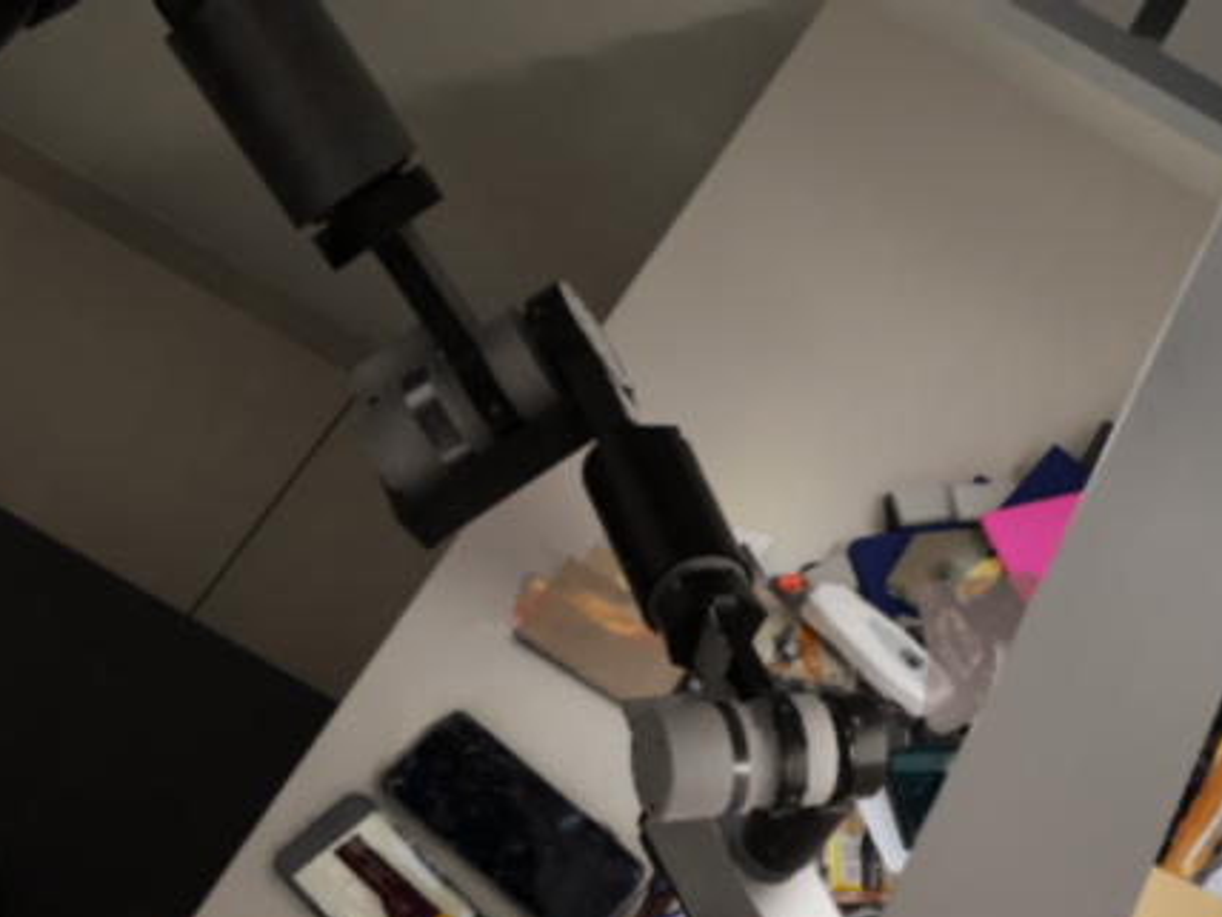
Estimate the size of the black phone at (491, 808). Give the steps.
Physical span: about 15.9 cm
Opposite edges: (418, 745), (614, 914)
Apparent span = sqrt((614 - 418)^2 + (914 - 745)^2) = 259 px
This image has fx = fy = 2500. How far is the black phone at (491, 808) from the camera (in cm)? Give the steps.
Depth = focal length * physical span / apparent span = 2500 * 15.9 / 259 = 153.5 cm
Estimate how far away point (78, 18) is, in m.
2.38
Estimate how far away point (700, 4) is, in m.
2.02
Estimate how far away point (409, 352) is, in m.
1.44
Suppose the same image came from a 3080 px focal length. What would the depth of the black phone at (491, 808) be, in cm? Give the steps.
Depth = focal length * physical span / apparent span = 3080 * 15.9 / 259 = 189.1 cm
